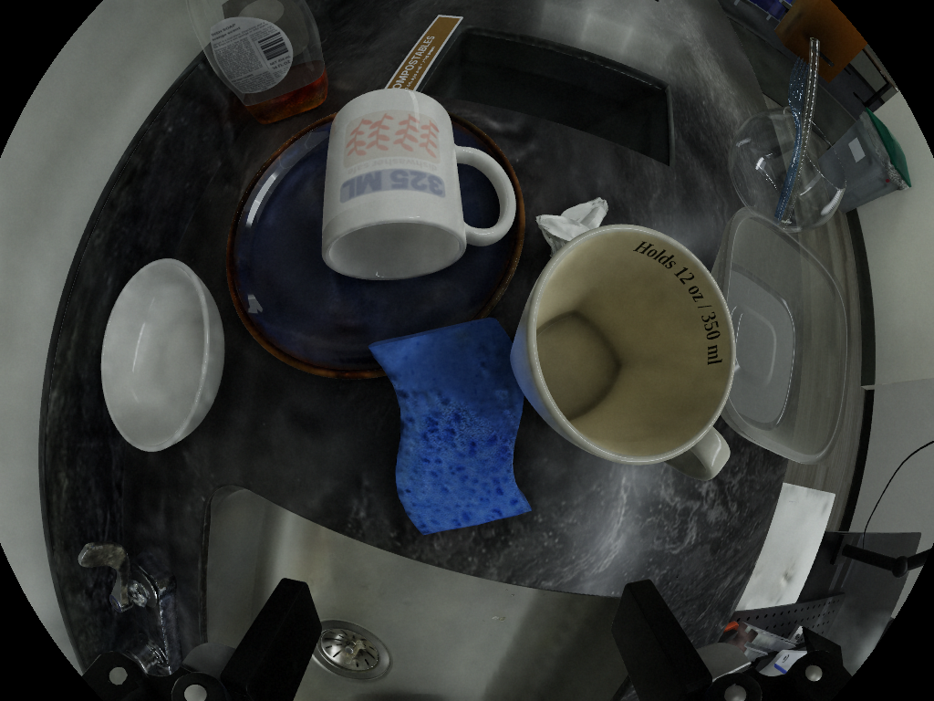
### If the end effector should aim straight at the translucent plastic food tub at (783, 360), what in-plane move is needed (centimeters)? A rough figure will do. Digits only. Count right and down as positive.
29, -5

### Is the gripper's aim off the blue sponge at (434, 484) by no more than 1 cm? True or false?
false

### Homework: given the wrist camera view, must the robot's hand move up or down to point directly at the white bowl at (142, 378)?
up

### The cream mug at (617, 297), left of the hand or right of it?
right

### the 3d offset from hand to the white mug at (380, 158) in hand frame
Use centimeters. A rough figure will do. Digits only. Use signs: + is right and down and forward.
-4, -16, 8

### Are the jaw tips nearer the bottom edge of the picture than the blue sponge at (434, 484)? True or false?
true

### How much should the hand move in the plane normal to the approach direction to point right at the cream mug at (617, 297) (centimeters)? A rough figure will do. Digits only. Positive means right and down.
8, -9

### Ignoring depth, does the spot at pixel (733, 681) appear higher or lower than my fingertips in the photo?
lower

